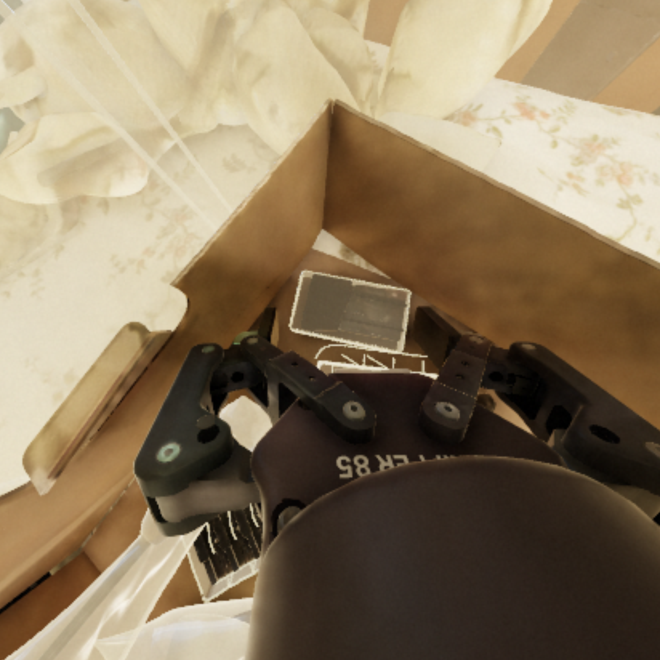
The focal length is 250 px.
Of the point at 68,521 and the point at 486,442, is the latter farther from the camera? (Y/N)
N.

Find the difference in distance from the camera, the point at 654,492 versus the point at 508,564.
5 cm.

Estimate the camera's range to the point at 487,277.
13 cm.

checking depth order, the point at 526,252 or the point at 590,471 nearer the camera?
The point at 590,471.

